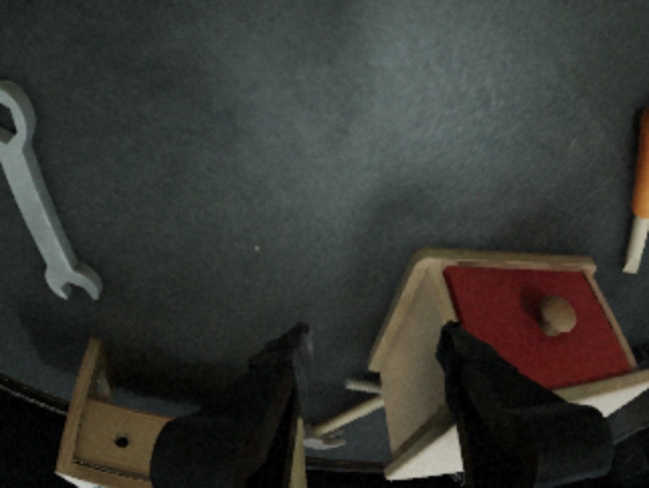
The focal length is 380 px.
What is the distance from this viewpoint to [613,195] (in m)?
0.19

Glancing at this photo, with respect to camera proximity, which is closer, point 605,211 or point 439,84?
point 439,84

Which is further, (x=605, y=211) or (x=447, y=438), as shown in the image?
(x=605, y=211)

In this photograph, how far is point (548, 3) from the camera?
0.12 m

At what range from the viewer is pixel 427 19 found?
12.9cm

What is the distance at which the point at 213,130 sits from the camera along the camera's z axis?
165 mm

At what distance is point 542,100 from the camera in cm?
15.2

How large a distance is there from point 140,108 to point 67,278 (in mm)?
143

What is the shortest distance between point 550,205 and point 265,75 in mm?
176

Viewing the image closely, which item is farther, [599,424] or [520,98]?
[520,98]

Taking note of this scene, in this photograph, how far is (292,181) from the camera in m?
0.19

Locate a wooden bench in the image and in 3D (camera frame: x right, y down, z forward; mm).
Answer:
(114, 470), at (-167, 174, 229)

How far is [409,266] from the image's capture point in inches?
8.99

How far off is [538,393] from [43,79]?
22.9cm

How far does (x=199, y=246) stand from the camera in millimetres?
218

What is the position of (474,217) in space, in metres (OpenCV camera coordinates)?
(0.086, -0.015, 0.206)

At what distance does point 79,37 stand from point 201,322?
21.1cm

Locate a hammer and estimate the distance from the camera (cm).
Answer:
(324, 430), 41.8 cm

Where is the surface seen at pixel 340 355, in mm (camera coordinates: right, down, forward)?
(13, 95, 316)
